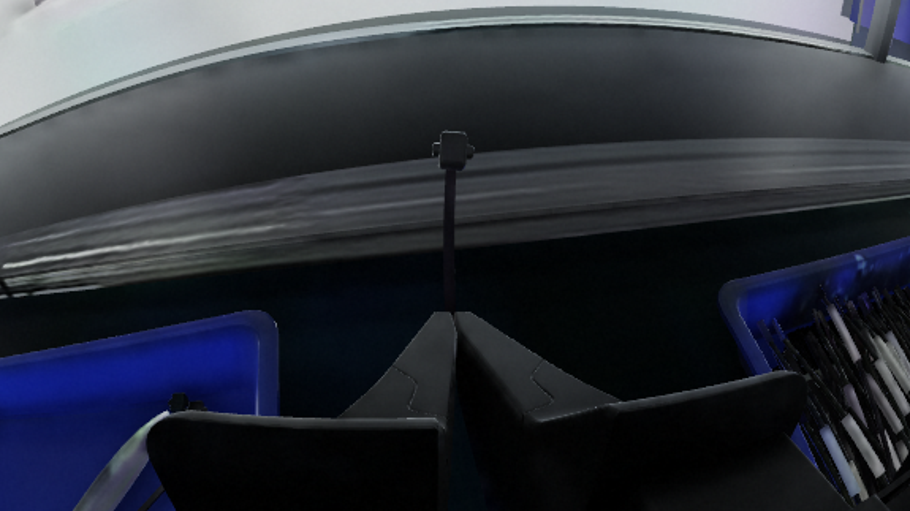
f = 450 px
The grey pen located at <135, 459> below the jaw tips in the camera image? yes
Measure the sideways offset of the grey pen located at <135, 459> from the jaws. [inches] left by 4.9
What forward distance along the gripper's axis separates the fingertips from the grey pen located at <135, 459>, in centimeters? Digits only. 1.3
